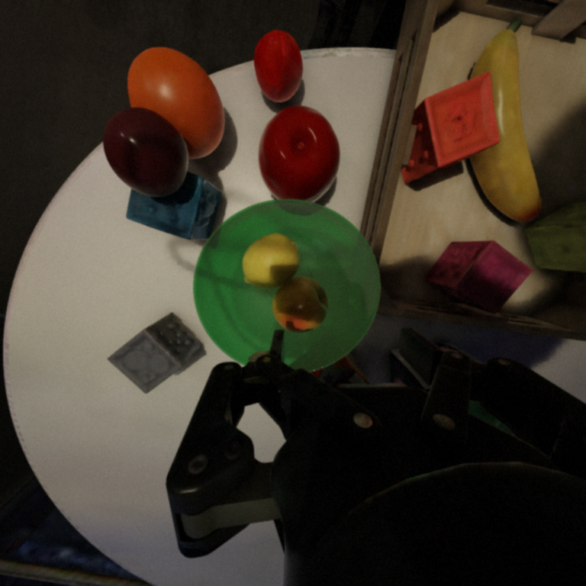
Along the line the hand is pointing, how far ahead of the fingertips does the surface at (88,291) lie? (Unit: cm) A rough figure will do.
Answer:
9
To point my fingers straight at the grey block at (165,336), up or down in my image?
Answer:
down
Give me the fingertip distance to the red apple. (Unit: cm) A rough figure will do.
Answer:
15
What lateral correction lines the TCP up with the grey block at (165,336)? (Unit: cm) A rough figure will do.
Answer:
18 left
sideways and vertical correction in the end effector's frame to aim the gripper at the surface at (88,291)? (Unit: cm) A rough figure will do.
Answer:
28 left, 1 up
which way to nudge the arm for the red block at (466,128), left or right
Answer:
right
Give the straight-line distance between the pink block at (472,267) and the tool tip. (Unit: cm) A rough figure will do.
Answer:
15
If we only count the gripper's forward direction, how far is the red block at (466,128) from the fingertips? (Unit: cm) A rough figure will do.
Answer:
5
